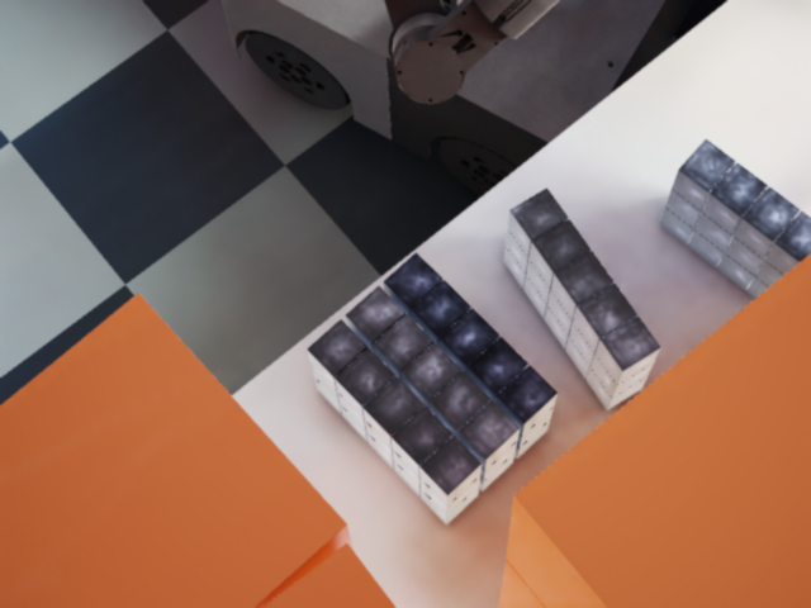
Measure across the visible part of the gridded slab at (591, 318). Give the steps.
Physical span ≈ 22.3 cm
Edge pixels: (514, 206), (641, 389)
Span in the image = √((641 − 514)² + (389 − 206)²) = 223 px
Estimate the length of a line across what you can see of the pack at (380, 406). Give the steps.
Physical span ≈ 21.8 cm
Edge pixels: (316, 340), (471, 501)
Span in the image = √((471 − 316)² + (501 − 340)²) = 223 px
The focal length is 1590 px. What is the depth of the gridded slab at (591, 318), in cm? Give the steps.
Depth = focal length × physical span ÷ span in the image = 1590 × 22.3 ÷ 223 = 159.0 cm
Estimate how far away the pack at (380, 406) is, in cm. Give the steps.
Depth = focal length × physical span ÷ span in the image = 1590 × 21.8 ÷ 223 = 155.4 cm
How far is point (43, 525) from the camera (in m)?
1.058
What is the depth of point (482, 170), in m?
2.324
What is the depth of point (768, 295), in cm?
74.8
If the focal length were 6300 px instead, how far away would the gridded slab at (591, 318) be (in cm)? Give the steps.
Depth = focal length × physical span ÷ span in the image = 6300 × 22.3 ÷ 223 = 630.0 cm
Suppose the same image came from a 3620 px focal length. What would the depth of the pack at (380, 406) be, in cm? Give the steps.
Depth = focal length × physical span ÷ span in the image = 3620 × 21.8 ÷ 223 = 353.9 cm
